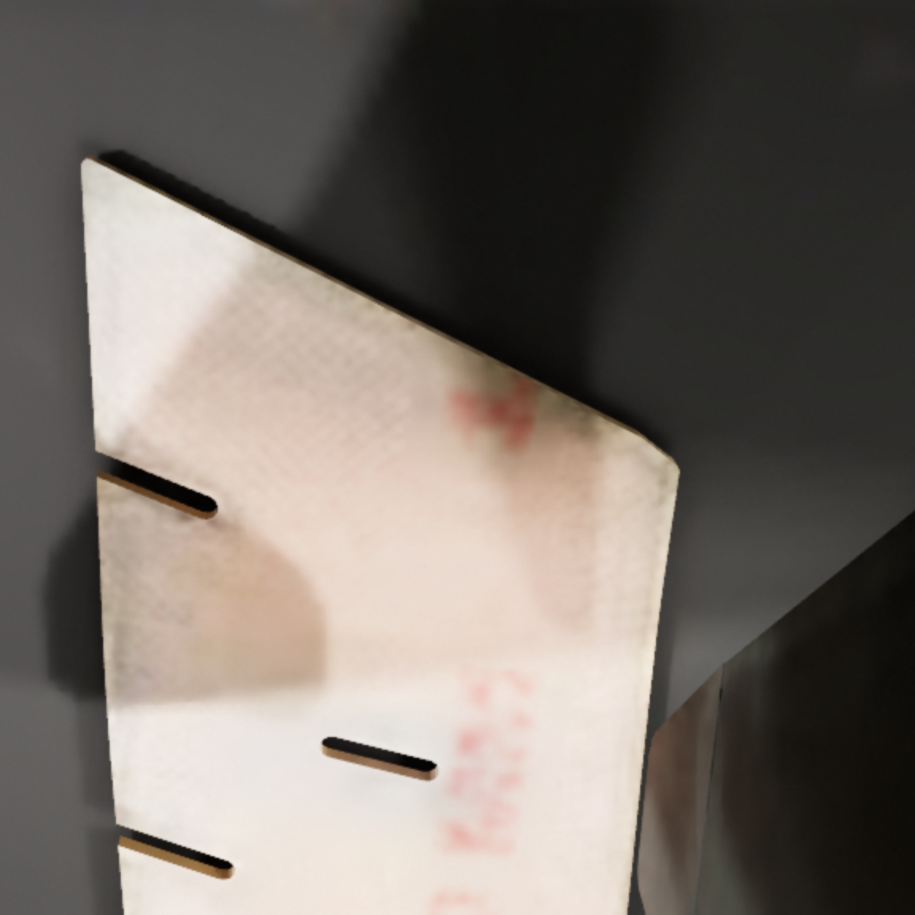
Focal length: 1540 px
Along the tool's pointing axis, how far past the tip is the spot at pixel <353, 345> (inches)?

0.7 inches more.

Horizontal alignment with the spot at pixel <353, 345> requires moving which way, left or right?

I'd say right.

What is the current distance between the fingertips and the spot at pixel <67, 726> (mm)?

Around 28 millimeters, I'd say.

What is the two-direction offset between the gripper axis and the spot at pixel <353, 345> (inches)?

It's 0.4 inches right and 0.7 inches up.

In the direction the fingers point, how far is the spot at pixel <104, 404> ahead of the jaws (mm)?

About 18 millimeters along the axis.

